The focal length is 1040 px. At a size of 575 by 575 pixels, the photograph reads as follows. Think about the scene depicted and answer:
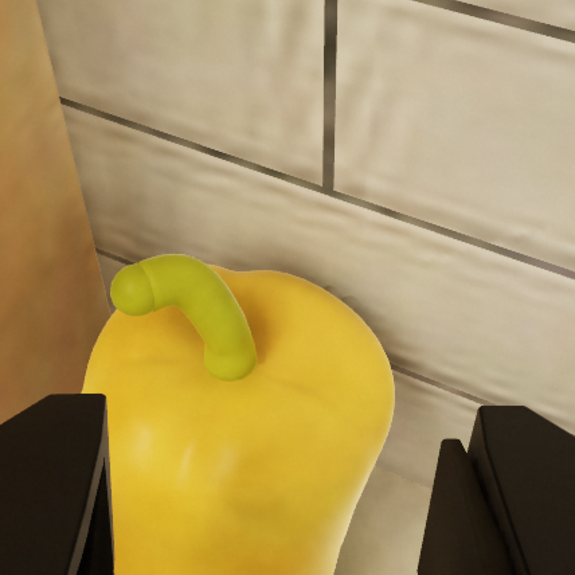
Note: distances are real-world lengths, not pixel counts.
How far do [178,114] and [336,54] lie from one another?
32 millimetres

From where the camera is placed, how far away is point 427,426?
18.6 centimetres

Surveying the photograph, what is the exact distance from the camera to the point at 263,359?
154 millimetres

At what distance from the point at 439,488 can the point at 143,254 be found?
0.306ft

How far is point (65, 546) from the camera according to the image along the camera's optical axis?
8.3 cm

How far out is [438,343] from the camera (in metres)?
0.166

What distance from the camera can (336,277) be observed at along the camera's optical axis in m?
0.165

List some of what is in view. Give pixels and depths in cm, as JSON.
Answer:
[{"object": "yellow bell pepper", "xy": [272, 367], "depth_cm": 15.3}]

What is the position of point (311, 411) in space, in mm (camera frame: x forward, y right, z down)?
(145, 3, 17)

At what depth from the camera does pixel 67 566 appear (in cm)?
8.2

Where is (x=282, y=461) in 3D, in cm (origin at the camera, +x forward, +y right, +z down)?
(14.1, -0.1, 2.3)

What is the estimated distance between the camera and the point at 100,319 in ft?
0.664

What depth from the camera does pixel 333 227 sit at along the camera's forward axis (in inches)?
6.13
